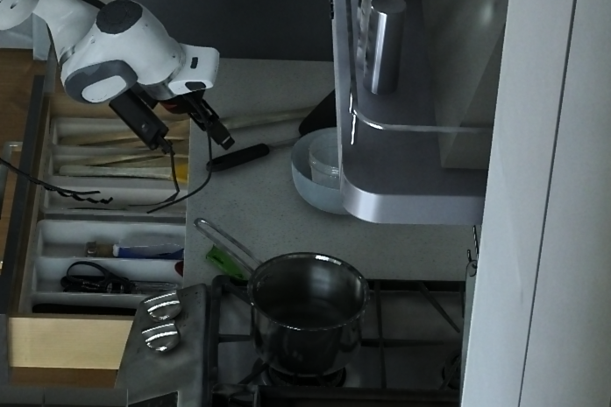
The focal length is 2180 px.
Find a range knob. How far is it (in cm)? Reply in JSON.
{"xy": [168, 334], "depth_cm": 318.1}
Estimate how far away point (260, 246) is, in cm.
342.0
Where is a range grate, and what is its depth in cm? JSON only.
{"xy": [393, 285], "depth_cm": 330.0}
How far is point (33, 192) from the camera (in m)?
3.621
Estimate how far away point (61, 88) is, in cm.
536.7
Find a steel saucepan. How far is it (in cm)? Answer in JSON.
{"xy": [317, 290], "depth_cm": 320.4}
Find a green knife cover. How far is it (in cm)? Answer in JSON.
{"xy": [228, 263], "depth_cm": 336.8}
